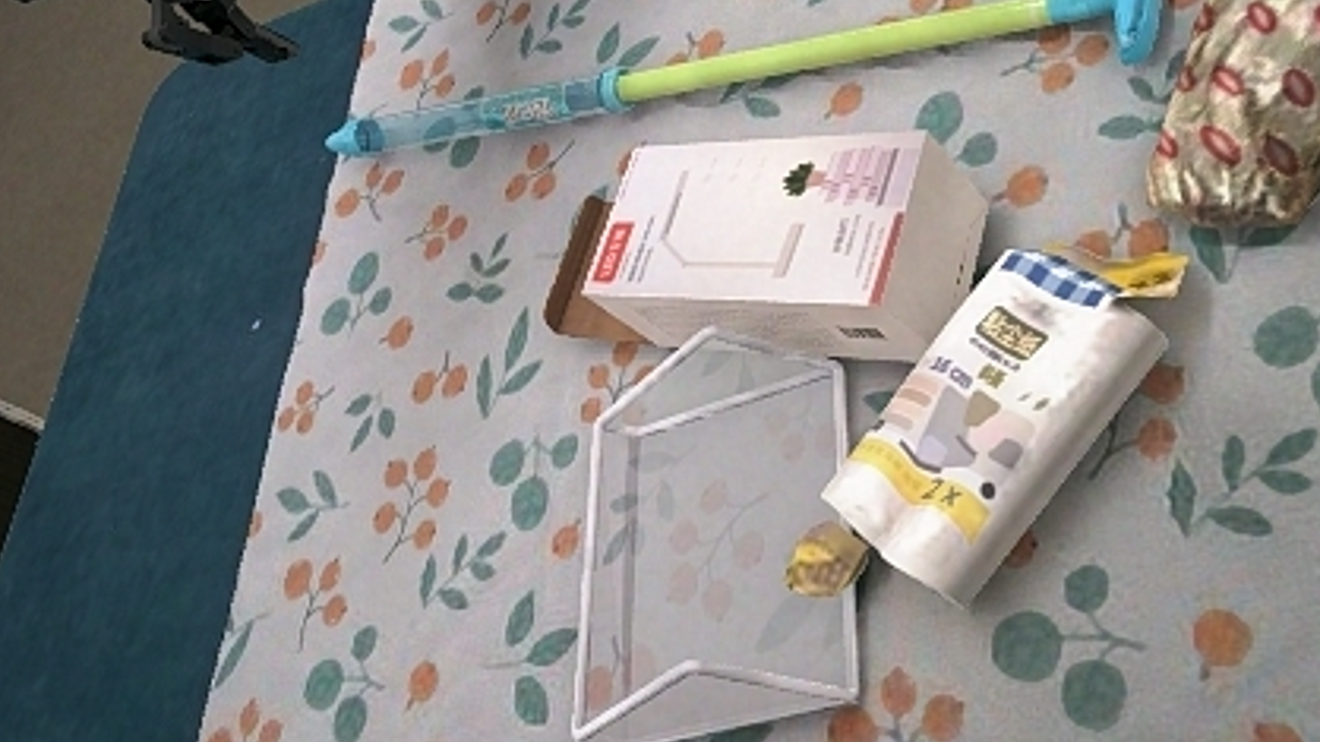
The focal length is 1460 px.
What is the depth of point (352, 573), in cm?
99.6
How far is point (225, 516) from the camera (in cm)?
110.4
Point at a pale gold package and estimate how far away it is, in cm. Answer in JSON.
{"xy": [1296, 52], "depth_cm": 72.0}
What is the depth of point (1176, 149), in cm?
73.7
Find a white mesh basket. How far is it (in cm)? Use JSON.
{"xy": [661, 528], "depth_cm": 85.5}
